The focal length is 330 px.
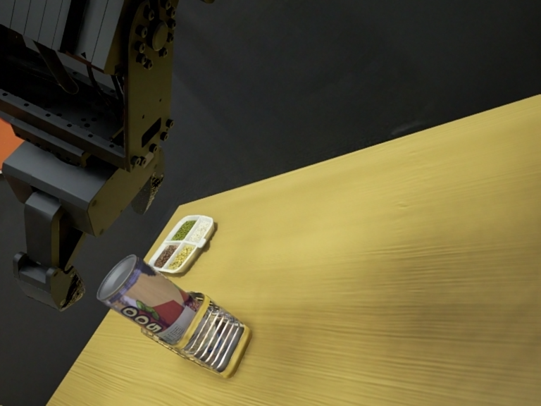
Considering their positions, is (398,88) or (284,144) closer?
(398,88)

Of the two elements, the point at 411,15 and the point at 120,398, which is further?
the point at 411,15

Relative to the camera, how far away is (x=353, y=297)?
0.411 metres

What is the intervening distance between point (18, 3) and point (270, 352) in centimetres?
42.3

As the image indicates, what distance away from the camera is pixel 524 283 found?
0.308 meters

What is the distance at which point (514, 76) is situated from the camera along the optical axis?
41.62 inches

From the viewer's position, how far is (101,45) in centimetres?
11.9

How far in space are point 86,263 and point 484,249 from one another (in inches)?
35.54

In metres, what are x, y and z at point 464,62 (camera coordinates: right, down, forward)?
(0.630, -0.456, 1.059)

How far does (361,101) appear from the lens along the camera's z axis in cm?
118.6

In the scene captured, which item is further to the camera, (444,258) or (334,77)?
(334,77)

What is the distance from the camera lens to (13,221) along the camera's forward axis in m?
0.773

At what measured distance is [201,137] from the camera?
1279 millimetres

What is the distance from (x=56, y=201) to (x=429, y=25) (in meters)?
1.153

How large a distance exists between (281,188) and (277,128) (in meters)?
0.628

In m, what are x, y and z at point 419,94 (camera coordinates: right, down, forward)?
(0.519, -0.379, 1.137)

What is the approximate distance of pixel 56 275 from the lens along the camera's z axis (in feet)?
0.702
